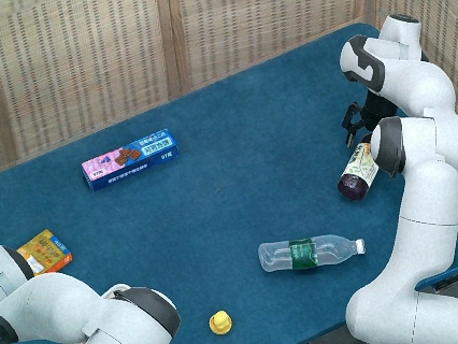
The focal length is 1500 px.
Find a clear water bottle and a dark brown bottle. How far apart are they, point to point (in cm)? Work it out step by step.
Clear water bottle: at (316, 249), depth ≈ 321.6 cm
Dark brown bottle: at (360, 182), depth ≈ 331.2 cm
Gap in the image plane ≈ 17.6 cm
Depth gap = 331.2 - 321.6 = 9.6 cm
Total distance = sqrt(gap in the image plane^2 + depth gap^2) = sqrt(17.6^2 + 9.6^2) = 20.0 cm
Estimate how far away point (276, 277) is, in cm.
324.7
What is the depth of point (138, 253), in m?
3.285
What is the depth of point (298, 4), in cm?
391.3
